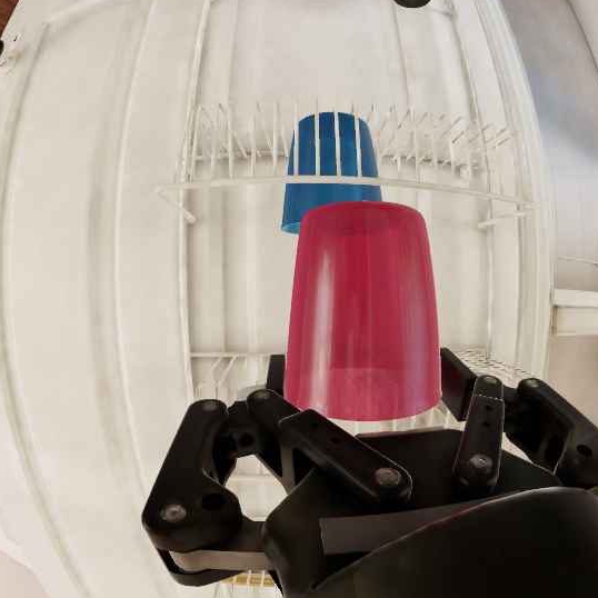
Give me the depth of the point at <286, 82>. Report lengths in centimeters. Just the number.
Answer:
31.6
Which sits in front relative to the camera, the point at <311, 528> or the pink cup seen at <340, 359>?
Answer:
point at <311, 528>
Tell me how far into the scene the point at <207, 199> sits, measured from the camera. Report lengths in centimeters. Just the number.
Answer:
31.7
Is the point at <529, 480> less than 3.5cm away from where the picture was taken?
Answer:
Nope.
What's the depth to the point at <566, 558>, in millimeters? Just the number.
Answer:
22
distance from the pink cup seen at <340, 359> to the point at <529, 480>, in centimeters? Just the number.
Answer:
7.8
